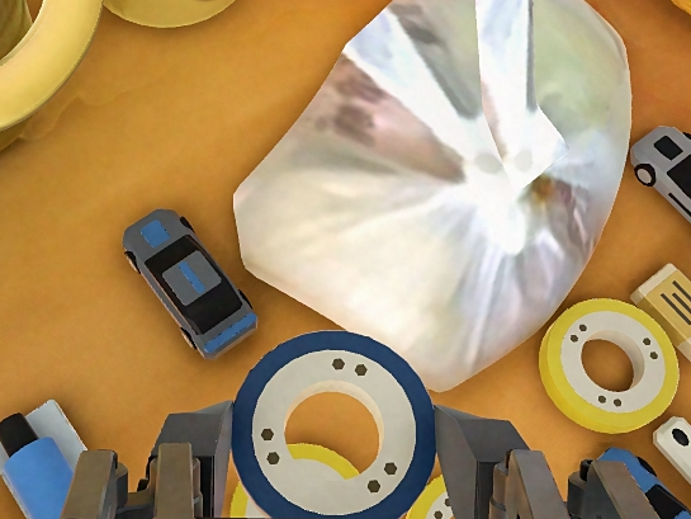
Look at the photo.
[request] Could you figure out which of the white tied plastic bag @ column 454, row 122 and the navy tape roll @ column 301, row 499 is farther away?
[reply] the white tied plastic bag
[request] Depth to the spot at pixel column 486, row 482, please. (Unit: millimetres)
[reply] approximately 173 millimetres
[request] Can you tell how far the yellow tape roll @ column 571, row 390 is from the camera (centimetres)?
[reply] approximately 35.1 centimetres
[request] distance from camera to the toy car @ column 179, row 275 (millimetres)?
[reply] approximately 347 millimetres
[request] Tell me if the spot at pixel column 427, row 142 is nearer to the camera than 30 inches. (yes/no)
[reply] yes
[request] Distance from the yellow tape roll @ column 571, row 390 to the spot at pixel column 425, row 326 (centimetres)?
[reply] approximately 6.6 centimetres
